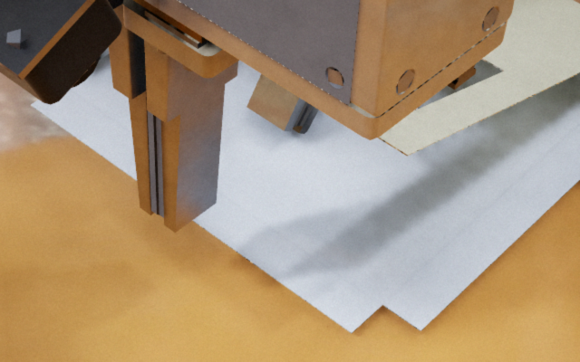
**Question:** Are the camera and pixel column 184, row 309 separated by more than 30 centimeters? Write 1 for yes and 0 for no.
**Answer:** 1

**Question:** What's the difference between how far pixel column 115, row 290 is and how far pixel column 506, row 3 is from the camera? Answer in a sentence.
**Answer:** Along the optical axis, pixel column 115, row 290 is offset behind pixel column 506, row 3 by 11.0 centimeters.

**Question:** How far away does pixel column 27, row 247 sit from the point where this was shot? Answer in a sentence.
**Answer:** The camera is separated from pixel column 27, row 247 by 39.8 centimeters.

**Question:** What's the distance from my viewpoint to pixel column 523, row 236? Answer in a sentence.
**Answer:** The image puts pixel column 523, row 236 at a depth of 40.4 centimeters.

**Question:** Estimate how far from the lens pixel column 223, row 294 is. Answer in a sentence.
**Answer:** From the viewpoint of this photo, pixel column 223, row 294 is 38.7 centimeters away.

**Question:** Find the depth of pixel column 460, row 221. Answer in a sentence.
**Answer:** Measured from the camera, pixel column 460, row 221 is 40.4 centimeters away.

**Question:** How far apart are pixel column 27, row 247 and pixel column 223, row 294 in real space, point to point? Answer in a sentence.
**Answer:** The 3D distance between pixel column 27, row 247 and pixel column 223, row 294 comes to 5.8 centimeters.

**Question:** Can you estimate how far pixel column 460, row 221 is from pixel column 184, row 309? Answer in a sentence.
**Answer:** As the crow flies, pixel column 184, row 309 to pixel column 460, row 221 is 8.4 centimeters.

